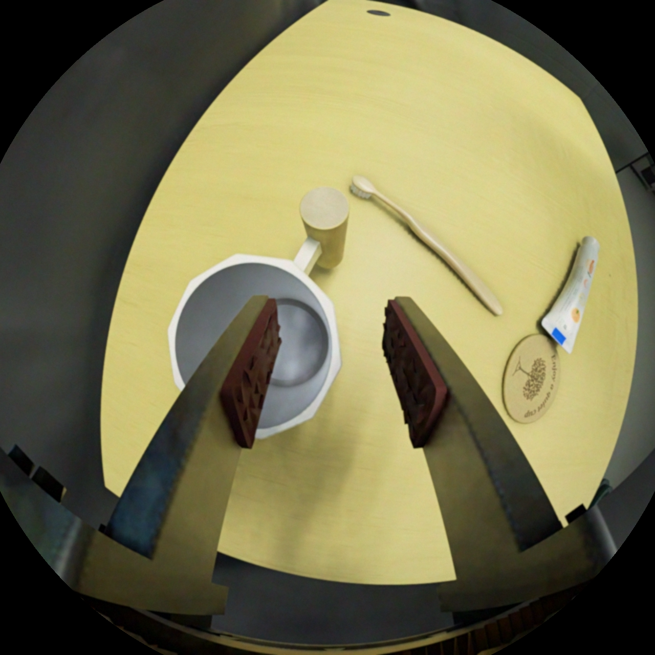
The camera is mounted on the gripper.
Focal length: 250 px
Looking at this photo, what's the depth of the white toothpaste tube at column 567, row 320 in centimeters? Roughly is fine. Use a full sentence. The white toothpaste tube at column 567, row 320 is at a depth of 18 cm.
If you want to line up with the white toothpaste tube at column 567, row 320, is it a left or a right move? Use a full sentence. The white toothpaste tube at column 567, row 320 lies to the gripper's right.
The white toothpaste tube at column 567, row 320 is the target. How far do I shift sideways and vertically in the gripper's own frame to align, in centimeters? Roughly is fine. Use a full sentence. Aligning the claw with the white toothpaste tube at column 567, row 320 in the tool frame takes 26 cm to the right and 5 cm down.
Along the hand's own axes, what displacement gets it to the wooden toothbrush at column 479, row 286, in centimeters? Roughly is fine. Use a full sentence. In gripper coordinates, the offset from the fingertips to the wooden toothbrush at column 479, row 286 is 14 cm to the right, 3 cm down and 13 cm forward.
